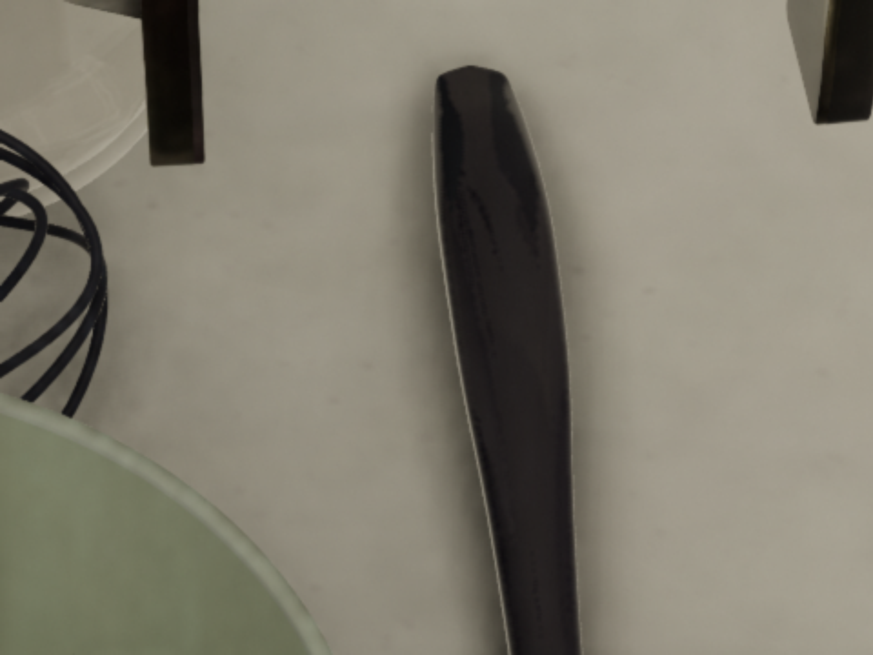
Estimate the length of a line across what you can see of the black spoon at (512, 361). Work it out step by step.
Physical size ≈ 1.7 cm
Edge pixels: (458, 369), (568, 353)
Apparent size = √((568 - 458)² + (369 - 353)²) = 111 px
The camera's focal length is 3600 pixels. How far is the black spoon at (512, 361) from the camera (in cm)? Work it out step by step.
Depth = focal length · physical size / apparent size = 3600 · 1.7 / 111 = 55.1 cm
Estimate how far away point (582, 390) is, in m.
0.560
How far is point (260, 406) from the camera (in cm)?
55.5
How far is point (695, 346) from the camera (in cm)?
56.7
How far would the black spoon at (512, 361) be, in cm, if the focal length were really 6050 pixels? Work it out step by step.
Depth = focal length · physical size / apparent size = 6050 · 1.7 / 111 = 92.7 cm
